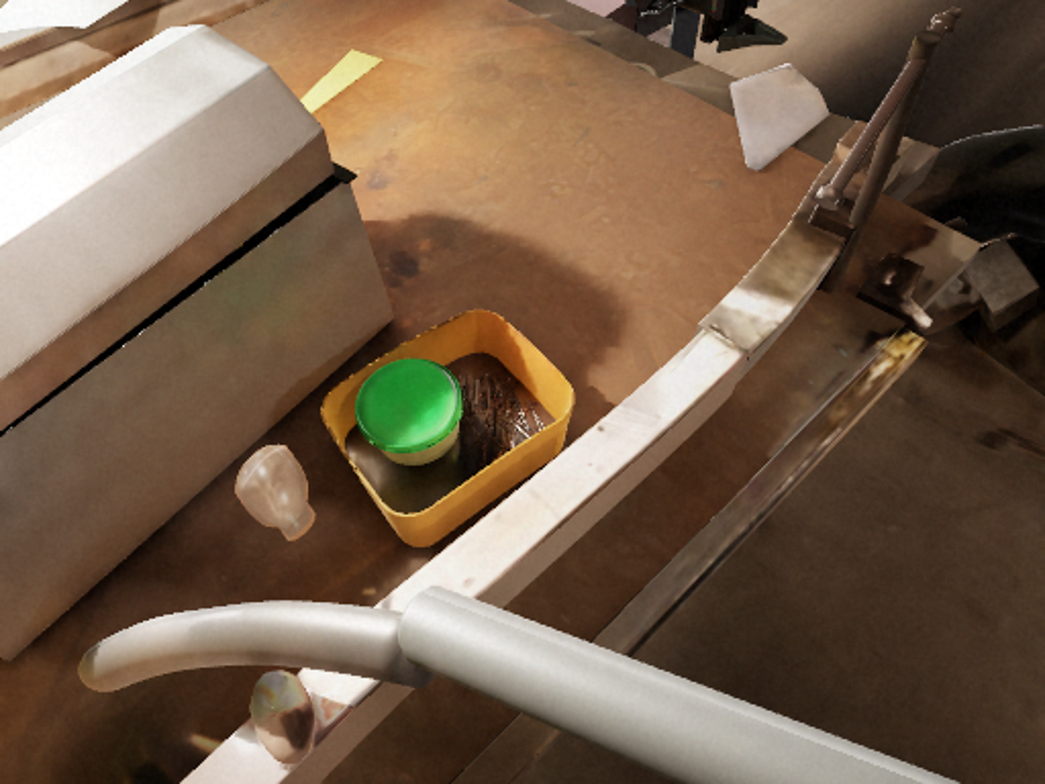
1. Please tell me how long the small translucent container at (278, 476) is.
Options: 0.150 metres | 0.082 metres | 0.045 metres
0.082 metres
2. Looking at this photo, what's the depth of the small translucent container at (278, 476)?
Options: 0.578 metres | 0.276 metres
0.578 metres
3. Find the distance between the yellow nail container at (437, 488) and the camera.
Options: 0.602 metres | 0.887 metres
0.602 metres
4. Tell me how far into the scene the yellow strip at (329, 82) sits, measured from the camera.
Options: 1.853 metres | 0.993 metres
0.993 metres
